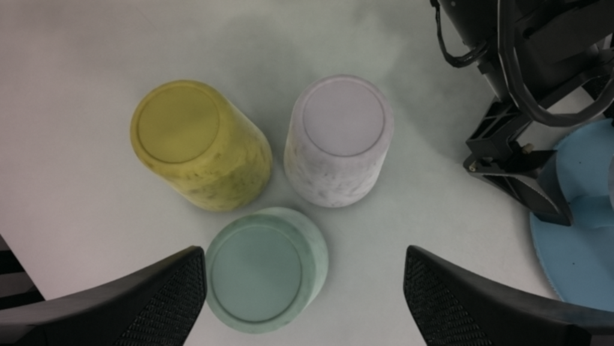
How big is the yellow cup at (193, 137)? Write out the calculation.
Physical size ≈ 10.0 cm
Opposite edges: (143, 98), (261, 190)
Size in the image = √((261 − 143)² + (190 − 98)²) = 150 px
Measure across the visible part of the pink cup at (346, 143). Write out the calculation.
Physical size ≈ 5.6 cm
Opposite edges: (289, 124), (385, 156)
Size in the image = √((385 − 289)² + (156 − 124)²) = 101 px
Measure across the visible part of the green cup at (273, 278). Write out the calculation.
Physical size ≈ 5.5 cm
Opposite edges: (223, 228), (304, 309)
Size in the image = √((304 − 223)² + (309 − 228)²) = 115 px
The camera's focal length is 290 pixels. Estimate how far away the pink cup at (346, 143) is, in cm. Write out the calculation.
Depth = focal length × physical size ÷ size in the image = 290 × 5.6 ÷ 101 = 16.1 cm
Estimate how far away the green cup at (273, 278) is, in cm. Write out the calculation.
Depth = focal length × physical size ÷ size in the image = 290 × 5.5 ÷ 115 = 13.9 cm
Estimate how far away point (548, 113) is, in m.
0.10
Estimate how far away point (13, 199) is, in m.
0.23
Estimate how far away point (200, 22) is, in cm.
26.7
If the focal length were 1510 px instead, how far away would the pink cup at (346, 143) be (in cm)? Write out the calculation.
Depth = focal length × physical size ÷ size in the image = 1510 × 5.6 ÷ 101 = 83.7 cm
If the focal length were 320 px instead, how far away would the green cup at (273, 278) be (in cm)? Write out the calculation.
Depth = focal length × physical size ÷ size in the image = 320 × 5.5 ÷ 115 = 15.3 cm
